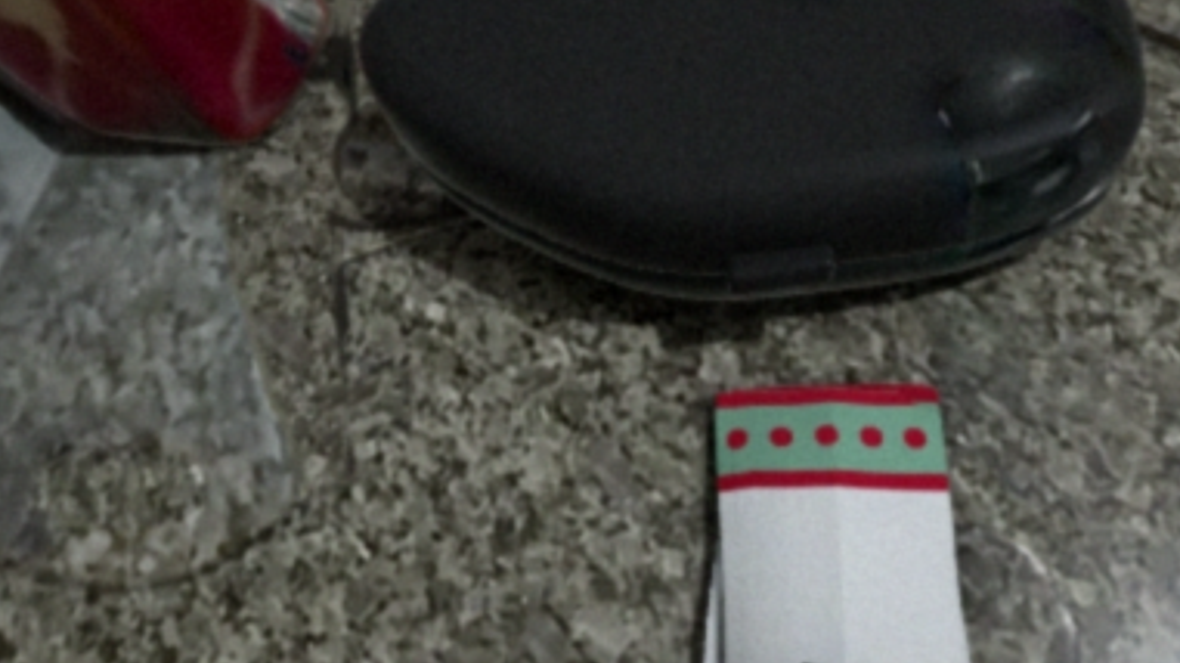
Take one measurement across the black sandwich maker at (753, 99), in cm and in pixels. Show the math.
Real span ≈ 24.0 cm
Opposite edges: (405, 150), (1139, 43)
Span in the image = √((1139 − 405)² + (150 − 43)²) = 742 px
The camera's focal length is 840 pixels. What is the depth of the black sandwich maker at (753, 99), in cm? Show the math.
Distance = focal length × real span / span in the image = 840 × 24.0 / 742 = 27.2 cm
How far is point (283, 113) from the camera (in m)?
0.381
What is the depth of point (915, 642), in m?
0.243
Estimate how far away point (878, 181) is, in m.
0.251
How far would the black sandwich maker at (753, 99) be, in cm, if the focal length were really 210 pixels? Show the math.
Distance = focal length × real span / span in the image = 210 × 24.0 / 742 = 6.8 cm
